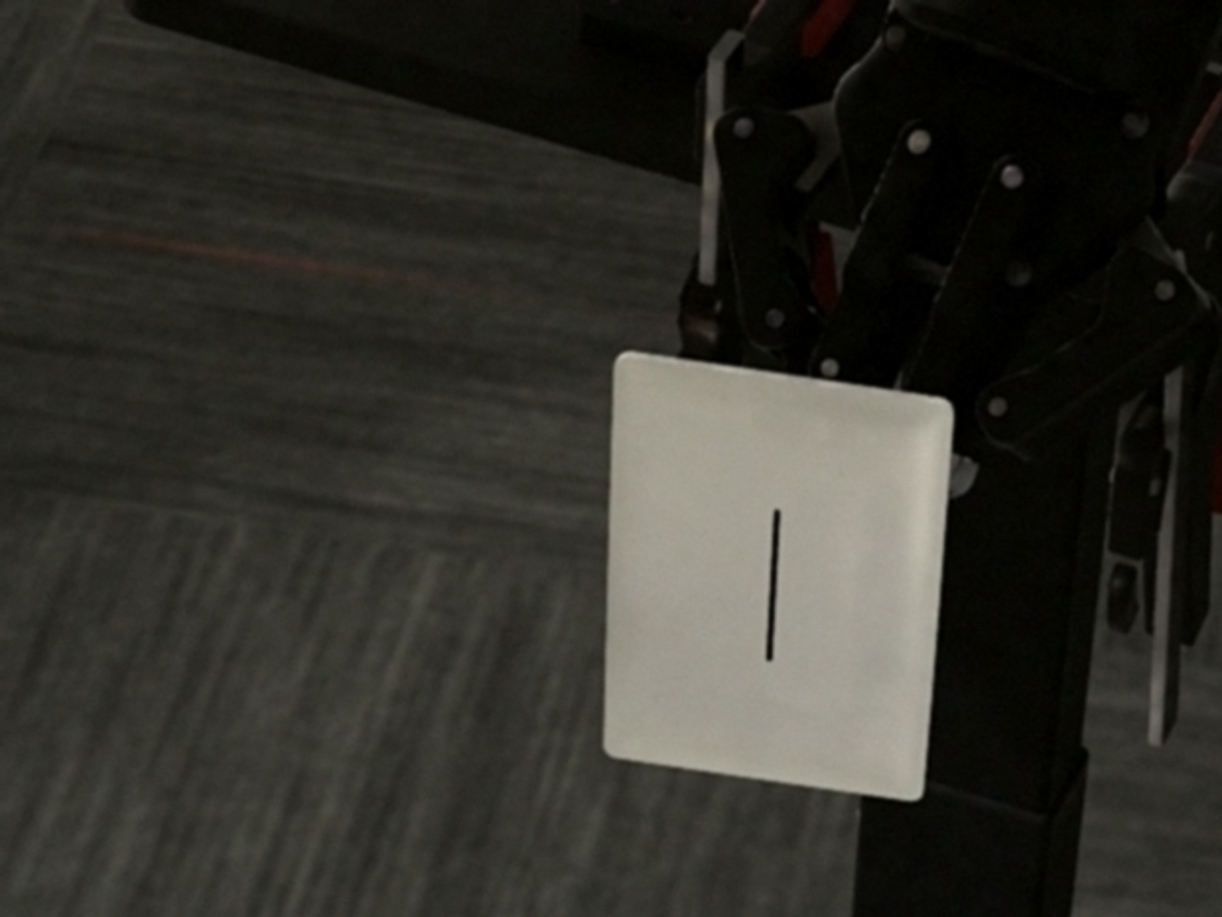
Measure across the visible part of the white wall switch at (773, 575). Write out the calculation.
Physical span ~ 7.6 cm
Endpoints: (609, 563), (939, 589)
Apparent span = sqrt((939 - 609)**2 + (589 - 563)**2) = 331 px
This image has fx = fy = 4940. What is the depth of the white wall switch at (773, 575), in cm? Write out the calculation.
Depth = focal length * physical span / apparent span = 4940 * 7.6 / 331 = 113.4 cm
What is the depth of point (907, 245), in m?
1.161
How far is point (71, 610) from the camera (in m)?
2.699
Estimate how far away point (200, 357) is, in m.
2.871
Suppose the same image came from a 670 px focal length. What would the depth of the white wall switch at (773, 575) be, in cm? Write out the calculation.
Depth = focal length * physical span / apparent span = 670 * 7.6 / 331 = 15.4 cm
